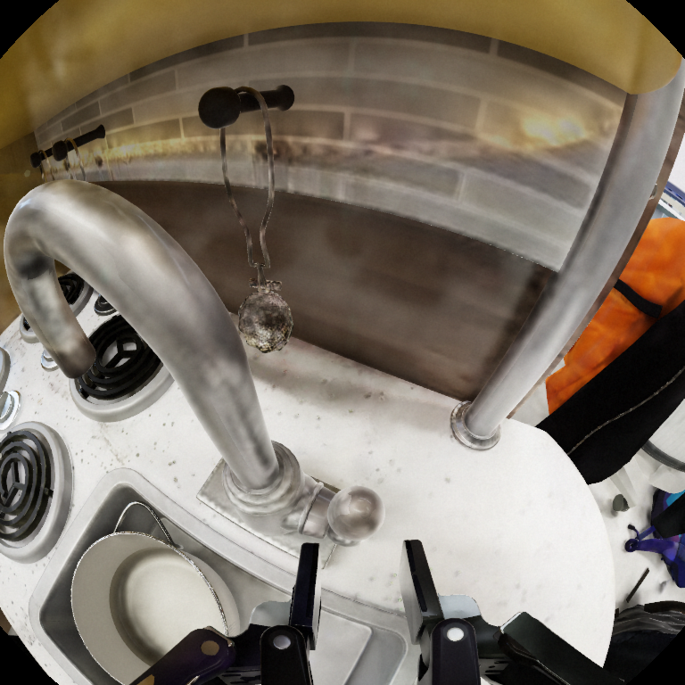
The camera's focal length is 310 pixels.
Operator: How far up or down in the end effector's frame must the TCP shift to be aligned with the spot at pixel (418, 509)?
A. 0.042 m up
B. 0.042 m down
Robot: B
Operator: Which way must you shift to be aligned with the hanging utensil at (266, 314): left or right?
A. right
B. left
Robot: B
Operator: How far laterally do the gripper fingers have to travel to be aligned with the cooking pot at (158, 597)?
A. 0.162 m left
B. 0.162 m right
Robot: A
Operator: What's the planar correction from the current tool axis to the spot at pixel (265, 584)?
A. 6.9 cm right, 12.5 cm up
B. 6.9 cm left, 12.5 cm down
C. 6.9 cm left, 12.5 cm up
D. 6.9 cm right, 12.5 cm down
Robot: B
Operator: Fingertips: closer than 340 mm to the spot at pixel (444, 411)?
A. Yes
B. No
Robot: A
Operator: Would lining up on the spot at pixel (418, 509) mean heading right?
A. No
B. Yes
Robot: B
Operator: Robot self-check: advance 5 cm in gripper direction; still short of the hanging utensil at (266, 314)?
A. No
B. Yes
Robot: B
